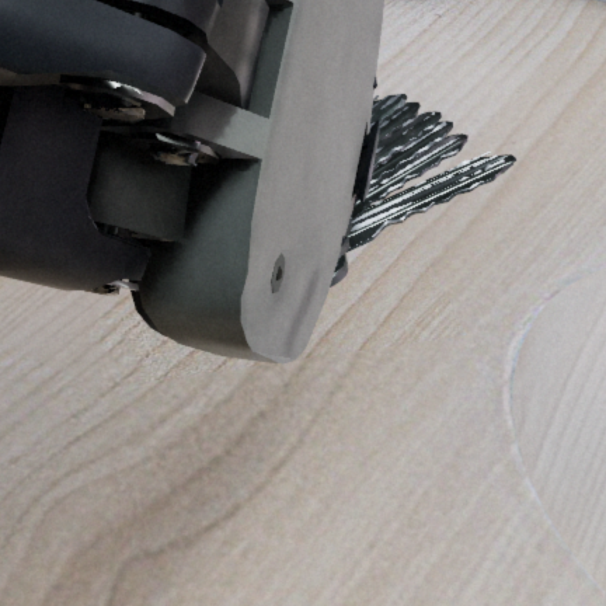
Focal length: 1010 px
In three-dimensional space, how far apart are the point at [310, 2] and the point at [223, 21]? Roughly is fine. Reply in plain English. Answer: About 1 inch apart.
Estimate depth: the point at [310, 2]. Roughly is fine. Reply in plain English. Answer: It's roughly 4 inches from the lens.
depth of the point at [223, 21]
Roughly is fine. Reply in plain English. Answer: I'd say 3 inches.
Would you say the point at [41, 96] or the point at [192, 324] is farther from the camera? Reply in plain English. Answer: The point at [192, 324] is further away.
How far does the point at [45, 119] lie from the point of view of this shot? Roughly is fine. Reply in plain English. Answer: I'd estimate 3 inches.
